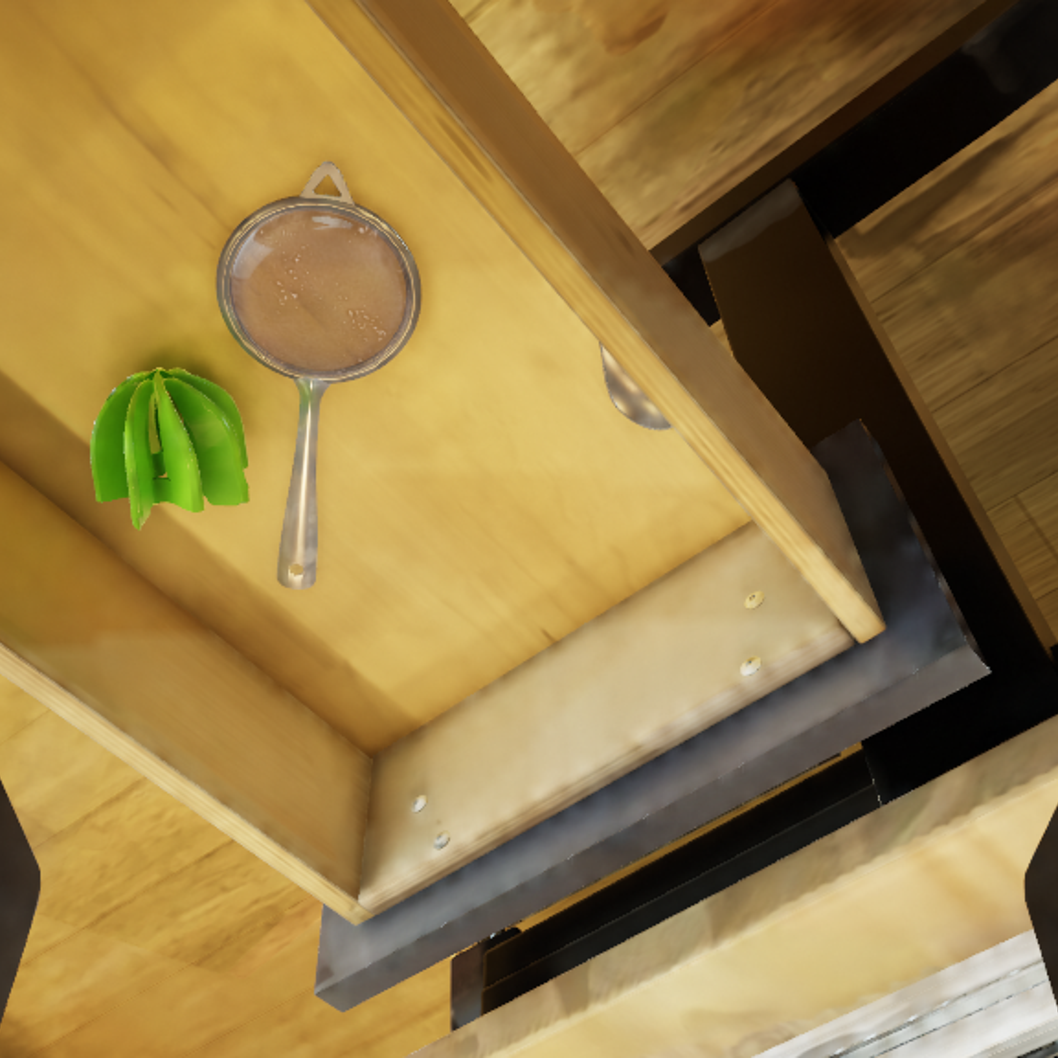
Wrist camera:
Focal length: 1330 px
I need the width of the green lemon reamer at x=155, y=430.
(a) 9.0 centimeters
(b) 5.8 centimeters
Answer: (b)
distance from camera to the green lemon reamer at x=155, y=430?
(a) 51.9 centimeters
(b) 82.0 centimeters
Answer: (a)
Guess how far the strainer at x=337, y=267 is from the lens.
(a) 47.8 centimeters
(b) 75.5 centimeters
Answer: (a)
